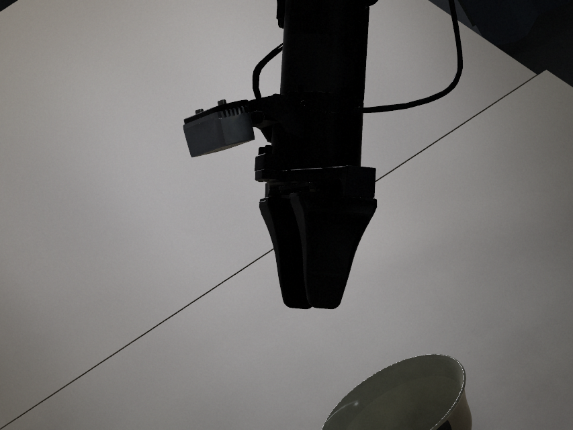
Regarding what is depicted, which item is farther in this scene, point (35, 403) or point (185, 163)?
point (185, 163)

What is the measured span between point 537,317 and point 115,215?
0.793 metres

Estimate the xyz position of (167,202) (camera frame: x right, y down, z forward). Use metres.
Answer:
(-0.132, -0.014, 2.363)

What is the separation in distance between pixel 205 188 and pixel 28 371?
302mm

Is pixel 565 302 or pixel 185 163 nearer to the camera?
pixel 565 302

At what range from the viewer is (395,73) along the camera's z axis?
232.5 centimetres

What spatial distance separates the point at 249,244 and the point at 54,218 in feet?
1.401

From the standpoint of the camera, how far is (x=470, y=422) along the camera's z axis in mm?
1617

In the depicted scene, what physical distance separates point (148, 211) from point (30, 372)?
0.278 meters

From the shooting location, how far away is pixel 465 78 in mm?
2215

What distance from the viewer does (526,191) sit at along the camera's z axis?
6.332 feet

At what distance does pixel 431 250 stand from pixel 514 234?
0.093m

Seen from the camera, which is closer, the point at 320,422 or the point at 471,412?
the point at 471,412

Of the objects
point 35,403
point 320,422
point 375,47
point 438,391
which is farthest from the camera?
point 375,47

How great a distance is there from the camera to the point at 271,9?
8.932ft

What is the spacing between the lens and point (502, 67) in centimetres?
218.8

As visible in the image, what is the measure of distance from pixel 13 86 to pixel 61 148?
14.36 inches

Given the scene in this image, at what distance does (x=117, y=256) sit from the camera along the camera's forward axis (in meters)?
2.309

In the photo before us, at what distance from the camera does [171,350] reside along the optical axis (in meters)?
2.044

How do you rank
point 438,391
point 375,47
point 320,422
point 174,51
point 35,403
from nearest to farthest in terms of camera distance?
point 438,391 → point 320,422 → point 35,403 → point 375,47 → point 174,51

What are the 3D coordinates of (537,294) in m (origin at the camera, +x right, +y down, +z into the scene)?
(0.209, 0.066, 1.764)

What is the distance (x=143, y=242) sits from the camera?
230.5 cm

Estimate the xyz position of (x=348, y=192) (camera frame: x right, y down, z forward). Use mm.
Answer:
(40, -14, 1348)
